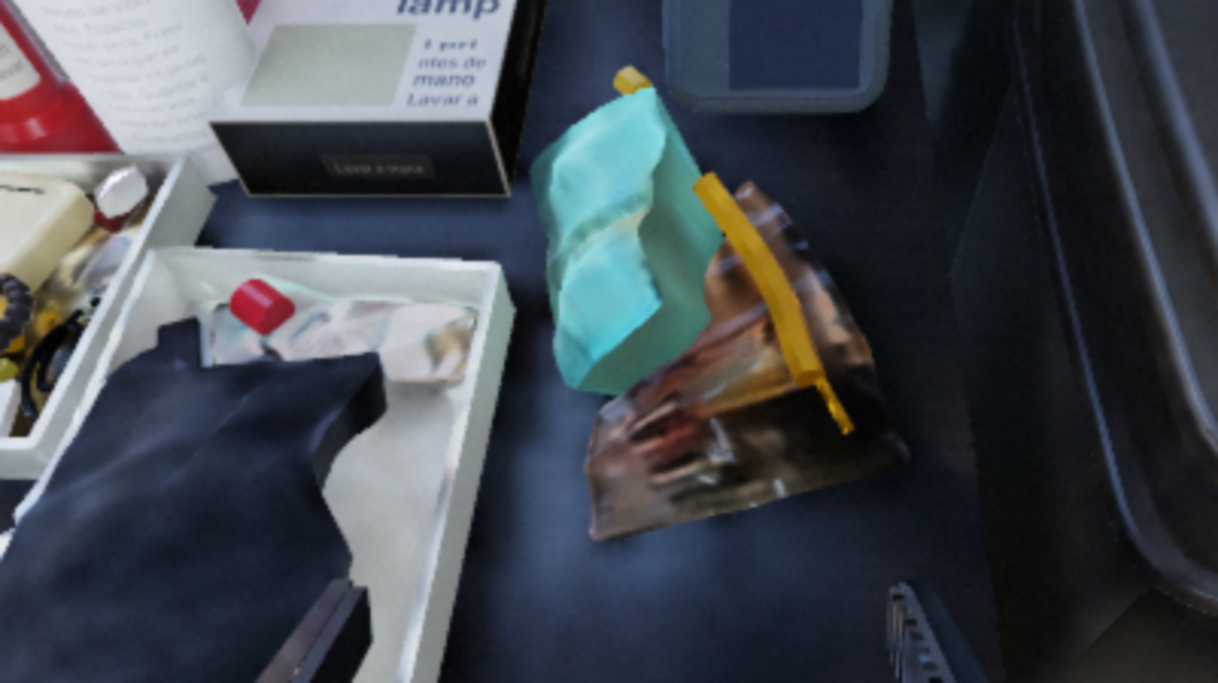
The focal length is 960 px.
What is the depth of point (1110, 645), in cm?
42.0
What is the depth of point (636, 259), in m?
0.310
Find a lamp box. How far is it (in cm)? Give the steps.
Position in the image: (435, 98)
Edges: (255, 51), (536, 51)
Apparent size = 536 − 255 = 281 px
True size ≈ 12.0 cm
Distance = focal length × true size / apparent size = 960 × 12.0 / 281 = 41.0 cm
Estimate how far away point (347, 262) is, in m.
0.351
